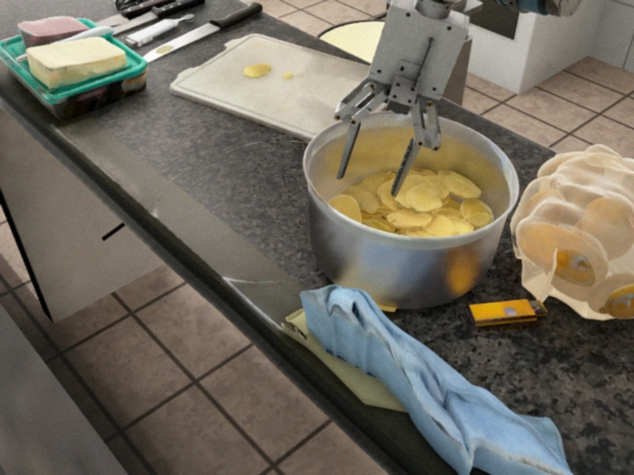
[request] Estimate the distance between the camera and the small yellow block at pixel (526, 308).
1: 1.392m 2: 2.430m 3: 0.798m 4: 4.241m
[reply] 3
[request] Need depth of the point at (59, 244) from the camera.
1: 1.869m 2: 0.933m
[reply] 1
[request] Distance from camera to the pale yellow cheese block at pixel (66, 63) minus distance to the point at (215, 252): what is it?
1: 0.111m 2: 0.221m 3: 0.056m
[reply] 2
[request] How much is the distance from the white cutting board at pixel (283, 108) to the small yellow block at pixel (526, 308)?
1: 0.172m 2: 0.308m 3: 0.553m 4: 0.096m
[reply] 3
